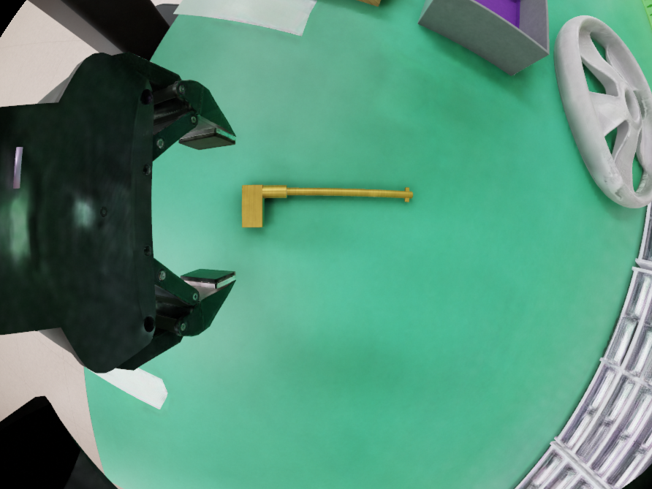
how much do we translate the arm in the plane normal to the approach direction to target the yellow l-shaped rod at (254, 213)
0.5 cm right, then 0.4 cm down

Please say if the container at (479, 9) is on the left or right of the tool.
right

For alignment with the surface at (410, 3), is a rightward move of the end effector required?
yes

Euclidean distance, fingertips → the surface at (355, 275)?
11.7 cm

